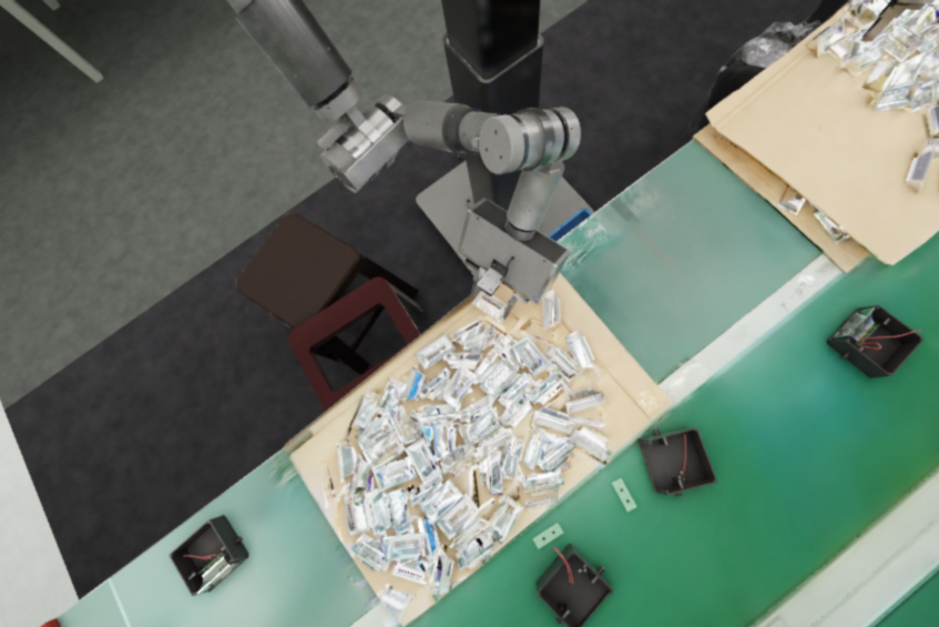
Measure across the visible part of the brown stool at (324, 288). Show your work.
True span ≈ 25.2 cm
Opposite edges: (301, 323), (353, 246)
Span in pixels = √((353 - 301)² + (323 - 246)²) = 93 px
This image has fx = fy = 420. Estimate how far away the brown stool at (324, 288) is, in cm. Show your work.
Depth = focal length × true span / span in pixels = 420 × 25.2 / 93 = 113.8 cm
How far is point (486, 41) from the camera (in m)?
0.769
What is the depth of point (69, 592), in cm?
142.5
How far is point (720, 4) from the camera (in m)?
1.710
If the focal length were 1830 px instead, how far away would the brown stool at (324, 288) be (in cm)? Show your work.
Depth = focal length × true span / span in pixels = 1830 × 25.2 / 93 = 495.9 cm
